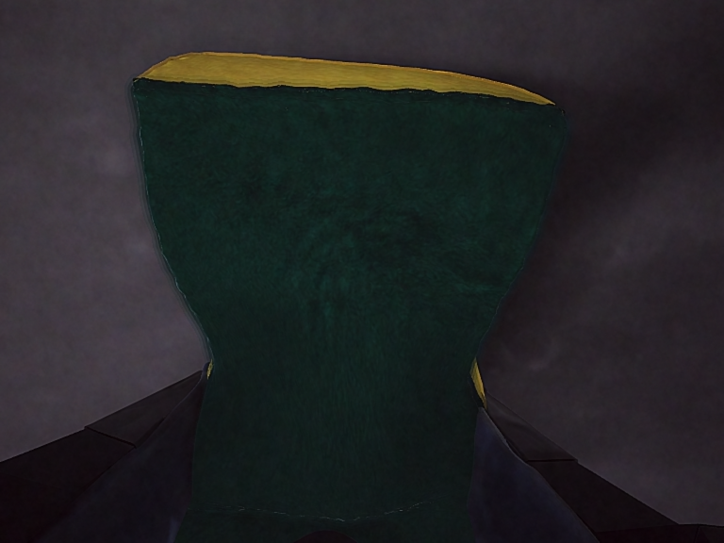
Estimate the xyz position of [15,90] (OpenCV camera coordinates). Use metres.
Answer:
(-0.079, -0.041, 0.141)

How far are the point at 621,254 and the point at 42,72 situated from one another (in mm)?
142

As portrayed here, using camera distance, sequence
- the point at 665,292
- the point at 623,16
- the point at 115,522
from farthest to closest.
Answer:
1. the point at 665,292
2. the point at 623,16
3. the point at 115,522

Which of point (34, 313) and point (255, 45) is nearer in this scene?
point (255, 45)

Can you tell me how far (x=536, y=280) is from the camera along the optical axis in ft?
0.503

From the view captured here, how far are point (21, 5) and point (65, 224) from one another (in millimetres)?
50

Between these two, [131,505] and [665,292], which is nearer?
[131,505]

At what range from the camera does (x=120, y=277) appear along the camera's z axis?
0.512 feet

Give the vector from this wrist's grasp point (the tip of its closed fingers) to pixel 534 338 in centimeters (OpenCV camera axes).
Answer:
(4.9, -1.1, 2.6)

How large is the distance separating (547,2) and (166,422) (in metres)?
0.113

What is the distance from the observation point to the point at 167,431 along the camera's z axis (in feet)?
0.327

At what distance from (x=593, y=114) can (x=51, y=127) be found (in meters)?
0.125

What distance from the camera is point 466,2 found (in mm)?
132

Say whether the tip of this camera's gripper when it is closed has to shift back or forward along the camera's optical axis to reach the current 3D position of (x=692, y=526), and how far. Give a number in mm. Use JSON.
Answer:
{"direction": "back", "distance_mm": 75}

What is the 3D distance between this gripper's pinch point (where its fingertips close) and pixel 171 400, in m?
0.038

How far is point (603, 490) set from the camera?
0.088m

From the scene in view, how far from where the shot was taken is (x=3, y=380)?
16.7 cm

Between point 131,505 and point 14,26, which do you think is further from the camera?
point 14,26

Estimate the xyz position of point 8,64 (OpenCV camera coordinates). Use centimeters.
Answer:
(-8.0, -4.7, 13.9)

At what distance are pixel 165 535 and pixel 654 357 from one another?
0.125m

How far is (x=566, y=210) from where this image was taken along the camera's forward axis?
0.482 ft

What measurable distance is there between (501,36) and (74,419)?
149 mm

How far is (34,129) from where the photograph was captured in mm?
144

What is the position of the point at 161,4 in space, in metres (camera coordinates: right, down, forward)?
(-0.043, -0.058, 0.134)

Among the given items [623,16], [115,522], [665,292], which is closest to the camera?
[115,522]

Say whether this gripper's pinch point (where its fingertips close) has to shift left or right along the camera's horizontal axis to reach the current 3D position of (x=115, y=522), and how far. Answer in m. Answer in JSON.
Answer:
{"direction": "left", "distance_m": 0.030}

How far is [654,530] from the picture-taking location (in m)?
0.065
